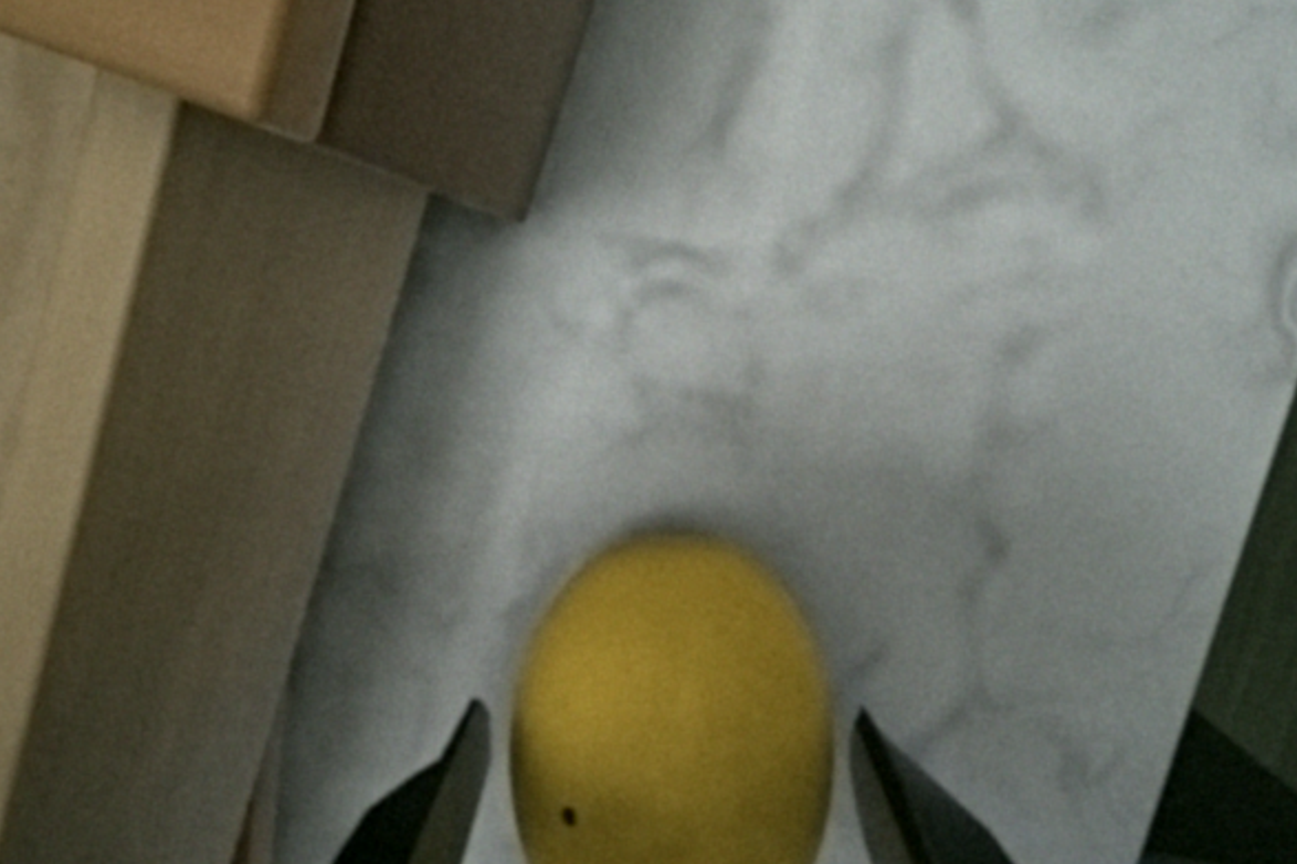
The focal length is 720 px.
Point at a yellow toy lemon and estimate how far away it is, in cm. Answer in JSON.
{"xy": [694, 862], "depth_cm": 14.6}
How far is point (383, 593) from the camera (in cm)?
20.5
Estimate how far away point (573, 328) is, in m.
0.195
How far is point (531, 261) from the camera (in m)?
0.192
